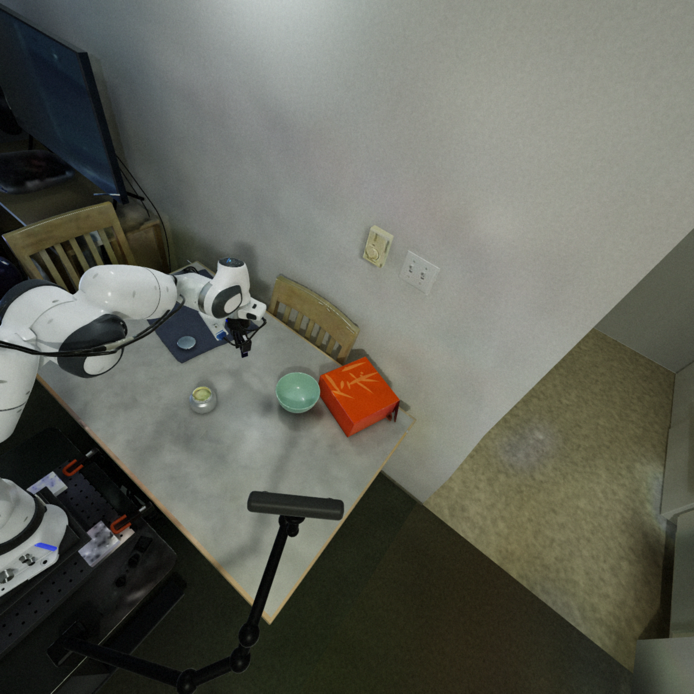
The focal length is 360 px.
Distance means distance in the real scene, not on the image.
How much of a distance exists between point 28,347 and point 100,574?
65.0 centimetres

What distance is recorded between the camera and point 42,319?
605mm

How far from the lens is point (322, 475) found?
44.96 inches

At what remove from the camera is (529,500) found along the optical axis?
2.041m

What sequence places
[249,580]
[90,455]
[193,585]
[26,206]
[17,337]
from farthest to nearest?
[26,206] → [193,585] → [90,455] → [249,580] → [17,337]

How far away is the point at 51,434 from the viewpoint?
109.2 centimetres

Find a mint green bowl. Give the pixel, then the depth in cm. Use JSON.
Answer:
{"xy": [299, 394], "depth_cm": 131.0}

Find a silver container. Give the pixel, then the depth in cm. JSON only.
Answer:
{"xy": [203, 397], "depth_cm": 118.6}

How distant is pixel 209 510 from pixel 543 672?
1615 millimetres

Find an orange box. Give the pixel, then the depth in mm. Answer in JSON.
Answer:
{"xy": [371, 402], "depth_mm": 1230}

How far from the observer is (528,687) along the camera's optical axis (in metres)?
1.500

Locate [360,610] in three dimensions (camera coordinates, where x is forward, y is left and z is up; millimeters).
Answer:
(1561, -57, -1131)

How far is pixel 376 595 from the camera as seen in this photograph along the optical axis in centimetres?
160.9

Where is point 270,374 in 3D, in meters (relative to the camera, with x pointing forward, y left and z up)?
(1.348, 0.284, -0.103)

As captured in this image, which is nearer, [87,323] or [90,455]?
[87,323]

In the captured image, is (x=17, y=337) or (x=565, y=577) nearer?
(x=17, y=337)

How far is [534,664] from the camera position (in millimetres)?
1554

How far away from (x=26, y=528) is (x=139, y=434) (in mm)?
369

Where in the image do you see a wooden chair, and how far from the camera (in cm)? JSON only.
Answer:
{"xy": [56, 232], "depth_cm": 148.6}

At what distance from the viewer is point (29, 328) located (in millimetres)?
603

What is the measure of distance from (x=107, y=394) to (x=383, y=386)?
35.81 inches
